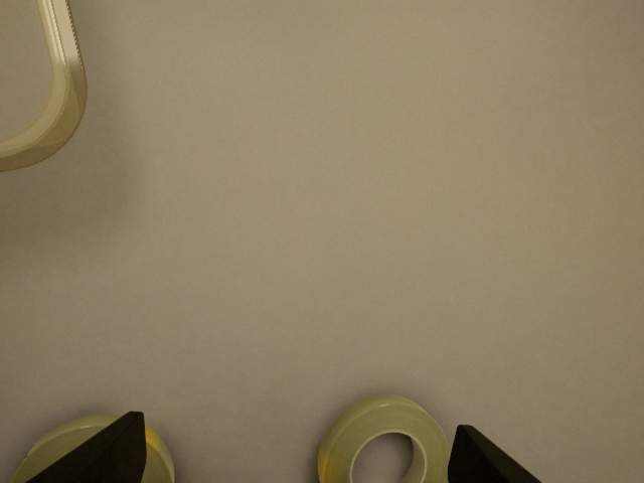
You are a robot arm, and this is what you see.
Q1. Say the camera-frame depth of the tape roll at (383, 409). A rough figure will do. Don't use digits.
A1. Nineteen centimetres

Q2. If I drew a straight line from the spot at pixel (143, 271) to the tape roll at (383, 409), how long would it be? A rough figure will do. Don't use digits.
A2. Ten centimetres

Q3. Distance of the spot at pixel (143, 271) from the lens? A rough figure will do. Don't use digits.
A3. Eighteen centimetres

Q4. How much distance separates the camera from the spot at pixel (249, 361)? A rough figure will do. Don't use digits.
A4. Nineteen centimetres

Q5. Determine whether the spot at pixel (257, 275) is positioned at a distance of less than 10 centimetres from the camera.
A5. Nope

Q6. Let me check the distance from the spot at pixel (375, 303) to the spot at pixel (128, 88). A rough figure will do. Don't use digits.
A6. Twelve centimetres

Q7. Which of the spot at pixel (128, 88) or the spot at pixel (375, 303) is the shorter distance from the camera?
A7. The spot at pixel (128, 88)

